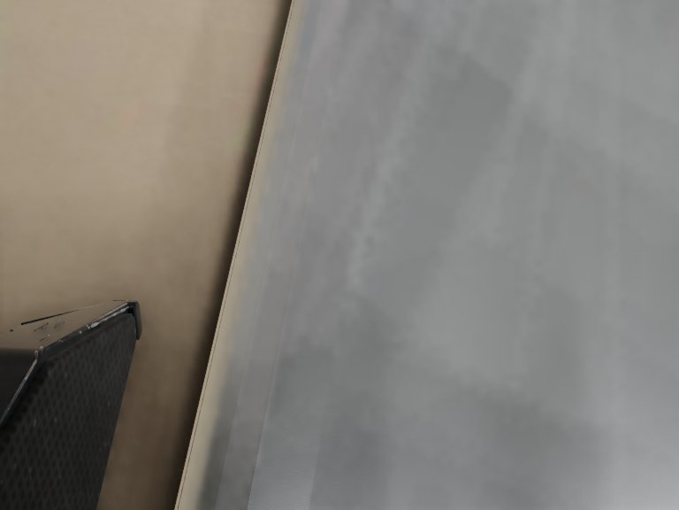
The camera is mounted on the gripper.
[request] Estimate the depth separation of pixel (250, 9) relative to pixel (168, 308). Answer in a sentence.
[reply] Behind pixel (168, 308), at a greater camera distance, sits pixel (250, 9), by 28 mm.
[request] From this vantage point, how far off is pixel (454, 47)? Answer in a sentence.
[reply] Pixel (454, 47) is at a depth of 156 mm.
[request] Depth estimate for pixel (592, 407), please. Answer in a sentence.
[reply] Measured from the camera, pixel (592, 407) is 137 mm away.
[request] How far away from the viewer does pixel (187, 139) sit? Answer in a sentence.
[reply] Pixel (187, 139) is at a depth of 151 mm.
